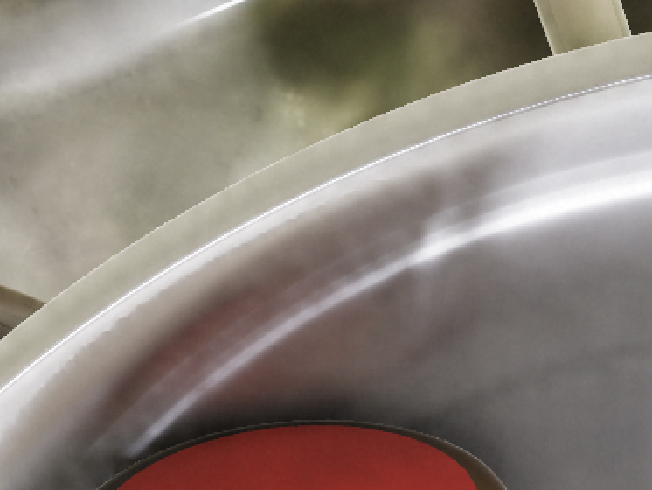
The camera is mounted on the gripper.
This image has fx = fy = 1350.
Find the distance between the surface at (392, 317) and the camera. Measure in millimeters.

Maybe 134 mm.

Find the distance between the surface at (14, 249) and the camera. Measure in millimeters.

Maybe 194 mm.

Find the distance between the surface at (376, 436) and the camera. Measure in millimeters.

Maybe 132 mm.

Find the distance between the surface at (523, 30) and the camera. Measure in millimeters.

Maybe 180 mm.

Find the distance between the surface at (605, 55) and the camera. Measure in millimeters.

Maybe 85 mm.

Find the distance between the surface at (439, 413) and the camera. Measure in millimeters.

Maybe 140 mm.

